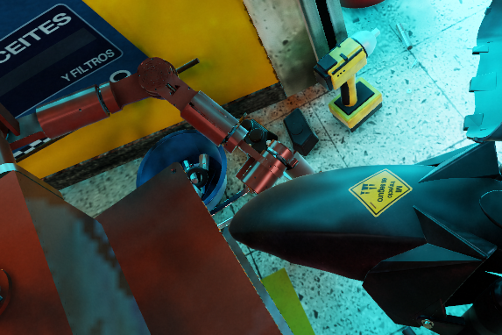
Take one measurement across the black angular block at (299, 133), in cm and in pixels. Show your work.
Real span: about 11.3 cm
Edge pixels: (288, 115), (310, 151)
Apparent span = sqrt((310 - 288)^2 + (151 - 115)^2) = 42 px
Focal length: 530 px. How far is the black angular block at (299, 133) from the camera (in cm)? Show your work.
Depth = focal length * real span / apparent span = 530 * 11.3 / 42 = 142.6 cm
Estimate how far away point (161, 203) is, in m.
1.097
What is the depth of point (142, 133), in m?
1.431
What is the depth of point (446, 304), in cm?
60.0
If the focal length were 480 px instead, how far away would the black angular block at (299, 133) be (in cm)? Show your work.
Depth = focal length * real span / apparent span = 480 * 11.3 / 42 = 129.1 cm
